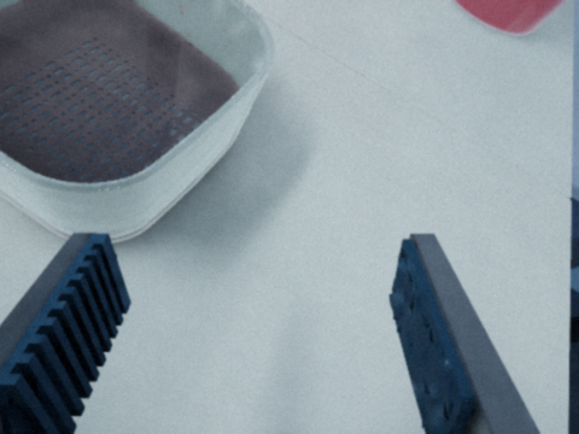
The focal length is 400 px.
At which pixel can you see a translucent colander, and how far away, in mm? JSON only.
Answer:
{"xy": [208, 33], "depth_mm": 246}

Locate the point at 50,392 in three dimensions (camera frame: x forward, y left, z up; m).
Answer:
(0.074, 0.044, -0.032)

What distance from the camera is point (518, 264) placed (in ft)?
1.013

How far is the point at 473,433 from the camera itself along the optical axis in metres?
0.063

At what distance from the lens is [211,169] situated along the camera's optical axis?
0.259 meters

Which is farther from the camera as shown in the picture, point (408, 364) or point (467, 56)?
point (467, 56)

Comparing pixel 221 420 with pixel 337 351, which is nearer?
pixel 221 420

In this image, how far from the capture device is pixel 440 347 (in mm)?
72

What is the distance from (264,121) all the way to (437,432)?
24.8 centimetres

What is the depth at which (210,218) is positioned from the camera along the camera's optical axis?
244mm

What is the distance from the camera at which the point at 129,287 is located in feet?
0.695

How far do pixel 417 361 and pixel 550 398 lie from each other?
0.250 metres

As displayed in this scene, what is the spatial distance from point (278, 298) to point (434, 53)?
307 mm

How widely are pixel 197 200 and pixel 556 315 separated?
0.275 meters

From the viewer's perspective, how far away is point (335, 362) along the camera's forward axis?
0.753ft

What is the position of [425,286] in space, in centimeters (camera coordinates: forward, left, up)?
(8.3, -2.8, -1.4)

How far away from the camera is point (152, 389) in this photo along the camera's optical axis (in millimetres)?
195
